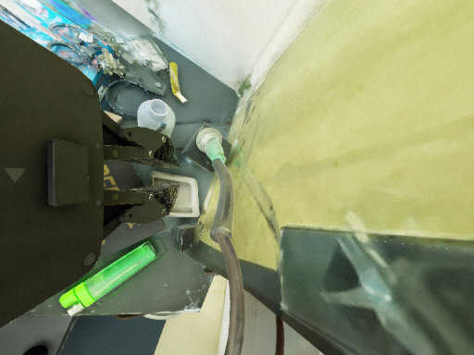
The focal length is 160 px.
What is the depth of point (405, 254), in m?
0.046
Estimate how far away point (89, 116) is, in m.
0.063
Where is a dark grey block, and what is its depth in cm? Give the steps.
Pixel: (185, 230)
Edge pixels: (183, 251), (185, 224)
Apparent size = √((185 − 183)² + (251 − 224)²) = 27 px
Real size ≈ 3.1 cm
Distance from the camera = focal length × real size ÷ apparent size = 160 × 3.1 ÷ 27 = 18.4 cm
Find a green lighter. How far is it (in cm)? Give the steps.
Pixel: (126, 267)
Edge pixels: (102, 269), (114, 286)
Apparent size = √((114 − 102)² + (286 − 269)²) = 21 px
Real size ≈ 2.2 cm
Distance from the camera = focal length × real size ÷ apparent size = 160 × 2.2 ÷ 21 = 16.8 cm
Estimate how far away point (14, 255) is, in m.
0.043
